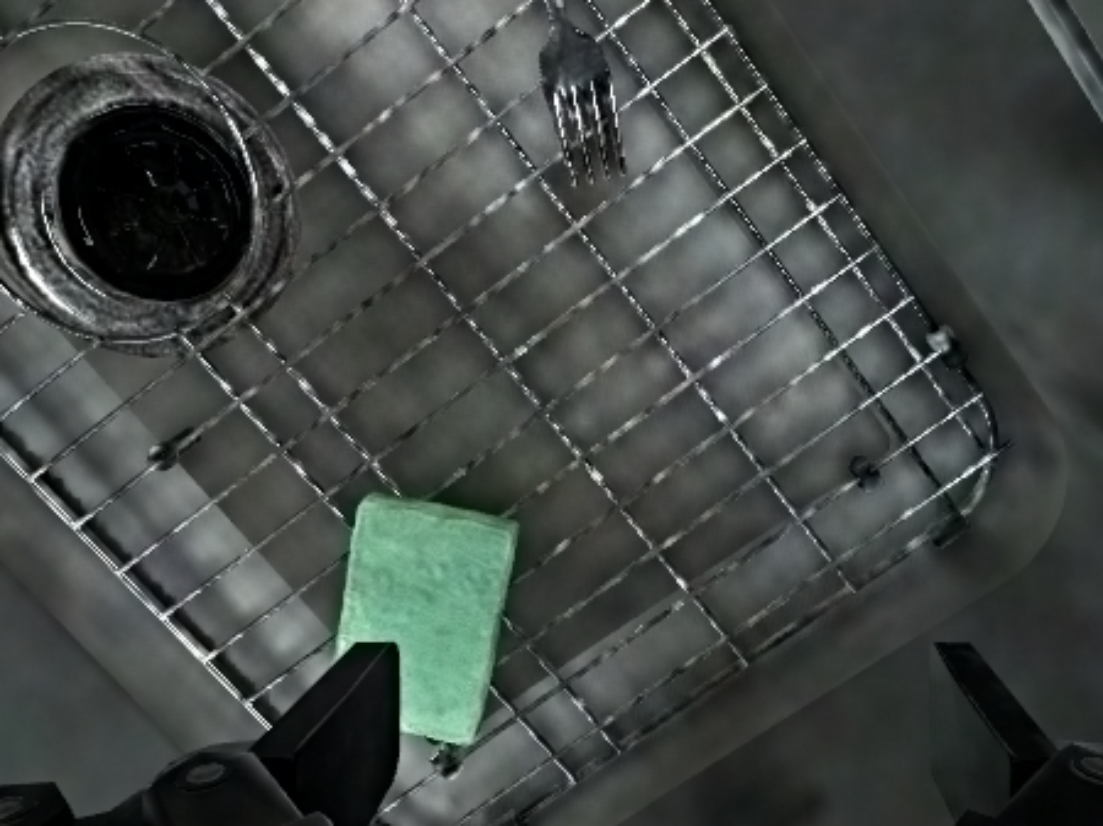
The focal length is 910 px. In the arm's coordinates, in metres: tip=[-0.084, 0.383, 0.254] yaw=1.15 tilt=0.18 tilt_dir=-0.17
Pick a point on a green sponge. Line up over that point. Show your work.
Green sponge: pixel (415, 596)
Going straight down, the gripper lands at: (655, 328)
Offset right in the image ≈ -0.104 m
Offset up in the image ≈ -0.109 m
Image right, in the arm's axes = (cos(yaw), sin(yaw)) = (cos(1.15), sin(1.15)) = (0.408, 0.913)
Image up, in the arm's axes = (-sin(yaw), cos(yaw)) = (-0.913, 0.408)
Move = offset right * image right + offset up * image up = -0.104 * (0.408, 0.913) + (-0.109) * (-0.913, 0.408) = (0.057, -0.139) m
Goal = tip + move = (-0.084, 0.383) + (0.057, -0.139) = (-0.027, 0.244) m
Distance to move = sqrt(0.057^2 + (-0.139)^2) = 0.150 m
Lined up already (within 0.02 m)? 0.150 >= 0.02, so no
